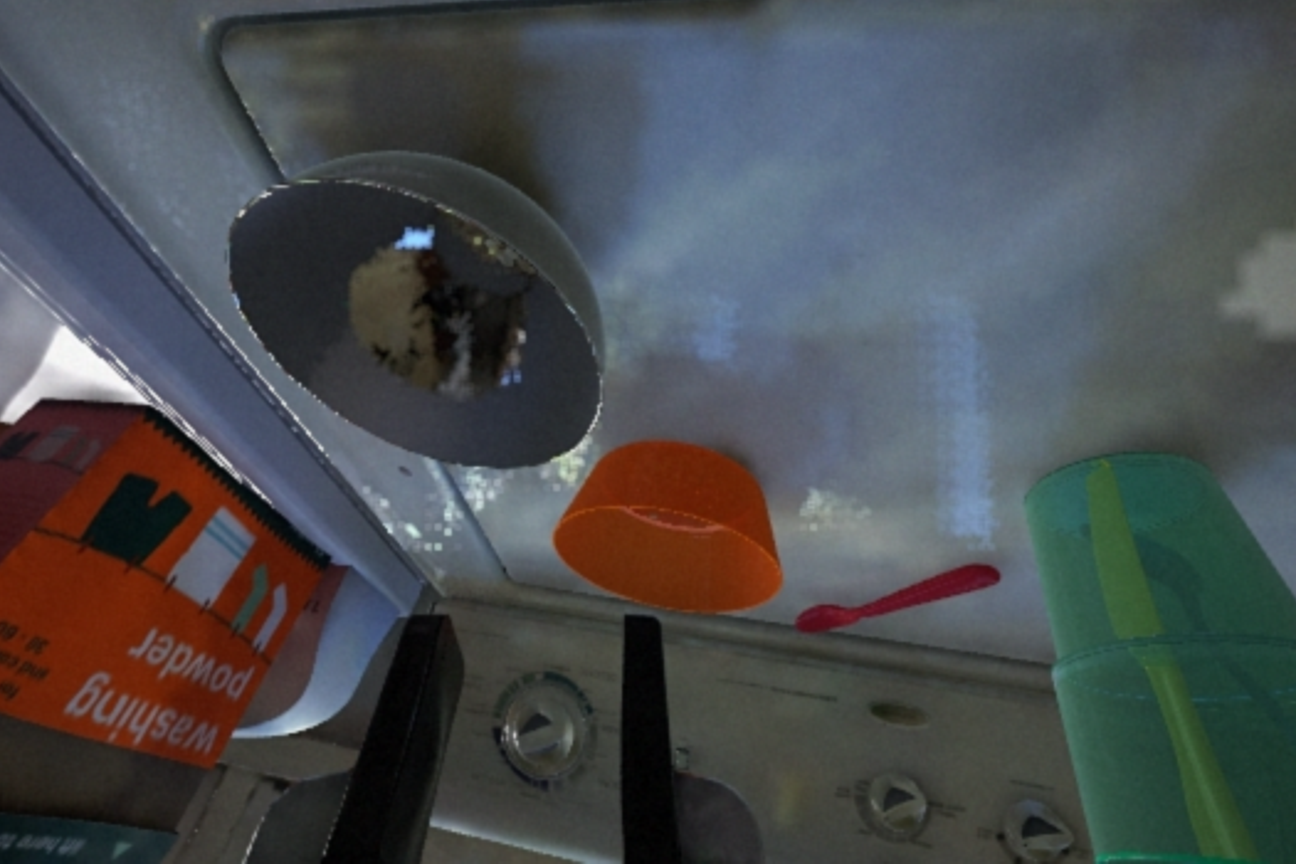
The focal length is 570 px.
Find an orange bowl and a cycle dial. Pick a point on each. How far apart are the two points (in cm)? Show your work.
Orange bowl: pixel (717, 499), depth ≈ 25.9 cm
Cycle dial: pixel (564, 724), depth ≈ 46.8 cm
Gap in the image plane ≈ 23.0 cm
Depth gap = 46.8 - 25.9 = 20.9 cm
Total distance = sqrt(gap in the image plane^2 + depth gap^2) = sqrt(23.0^2 + 20.9^2) = 31.1 cm
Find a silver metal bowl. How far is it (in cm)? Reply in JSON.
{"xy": [327, 260], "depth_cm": 20.6}
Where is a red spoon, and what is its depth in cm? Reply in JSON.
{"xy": [966, 573], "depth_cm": 32.3}
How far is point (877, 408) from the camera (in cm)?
24.5
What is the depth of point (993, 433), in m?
0.24
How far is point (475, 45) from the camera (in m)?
0.17
